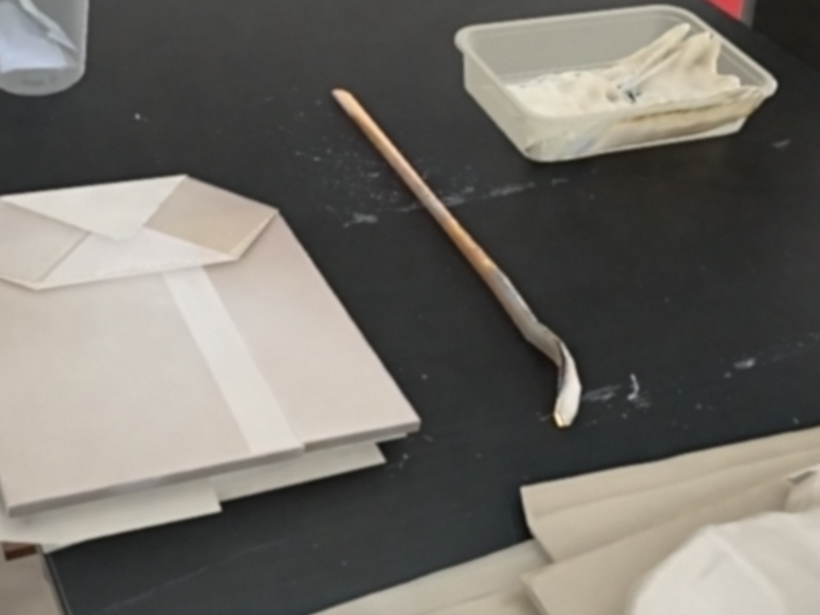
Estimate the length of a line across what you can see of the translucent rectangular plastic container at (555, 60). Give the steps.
Physical size ~ 17.8 cm
Opposite edges: (474, 97), (757, 65)
Size in the image = sqrt((757 - 474)**2 + (97 - 65)**2) = 285 px
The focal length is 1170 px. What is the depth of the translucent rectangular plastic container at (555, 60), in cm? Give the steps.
Depth = focal length * physical size / size in the image = 1170 * 17.8 / 285 = 73.1 cm
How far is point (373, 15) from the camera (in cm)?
83.7
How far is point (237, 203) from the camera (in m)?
0.608
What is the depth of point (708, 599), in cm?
40.7
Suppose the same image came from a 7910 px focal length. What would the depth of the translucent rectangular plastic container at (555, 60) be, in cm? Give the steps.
Depth = focal length * physical size / size in the image = 7910 * 17.8 / 285 = 494.0 cm
